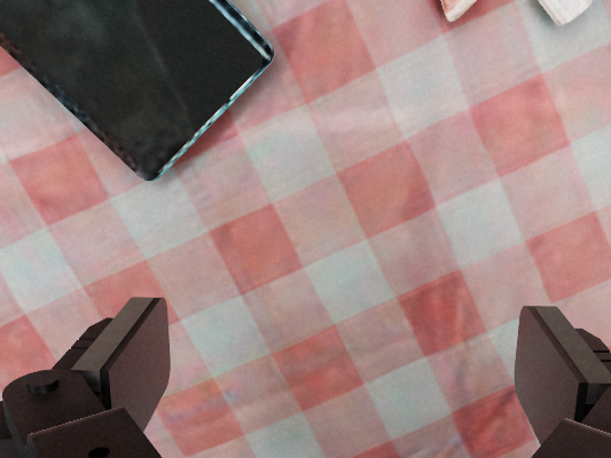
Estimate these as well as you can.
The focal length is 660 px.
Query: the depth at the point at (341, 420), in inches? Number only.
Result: 12.0
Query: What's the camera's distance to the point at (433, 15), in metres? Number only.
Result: 0.255
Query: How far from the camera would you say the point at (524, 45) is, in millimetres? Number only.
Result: 256
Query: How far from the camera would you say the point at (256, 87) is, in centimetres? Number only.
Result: 26.6
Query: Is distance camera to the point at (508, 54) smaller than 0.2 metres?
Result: no
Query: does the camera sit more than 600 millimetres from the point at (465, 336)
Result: no
